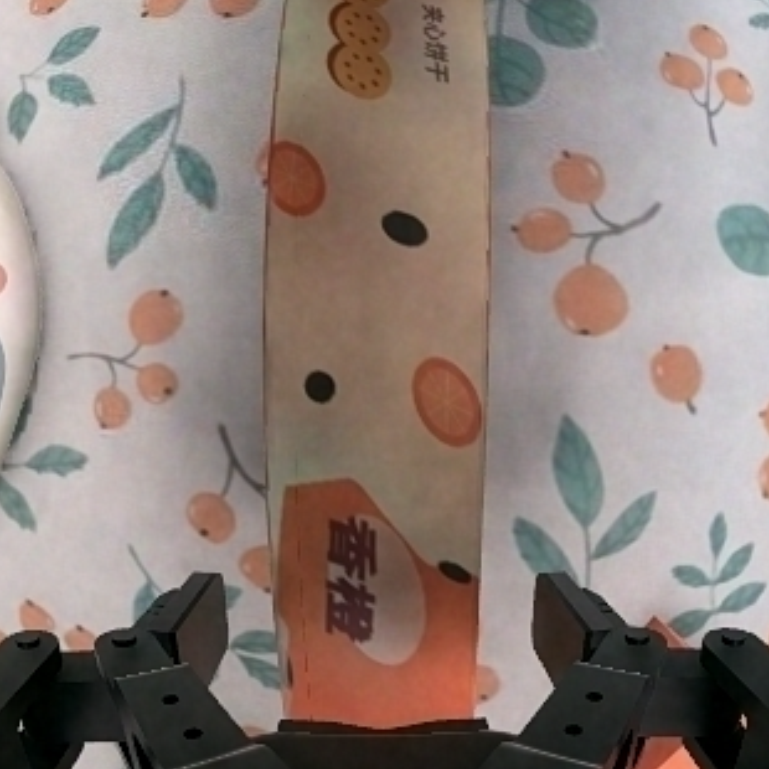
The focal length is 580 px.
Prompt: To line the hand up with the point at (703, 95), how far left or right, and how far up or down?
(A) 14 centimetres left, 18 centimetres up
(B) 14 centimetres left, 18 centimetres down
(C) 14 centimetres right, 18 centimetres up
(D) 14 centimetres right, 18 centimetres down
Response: C

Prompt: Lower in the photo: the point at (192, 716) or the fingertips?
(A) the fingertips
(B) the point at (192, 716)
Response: B

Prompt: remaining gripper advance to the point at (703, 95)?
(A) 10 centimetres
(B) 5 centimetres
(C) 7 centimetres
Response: C

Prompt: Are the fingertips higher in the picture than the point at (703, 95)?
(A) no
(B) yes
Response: A

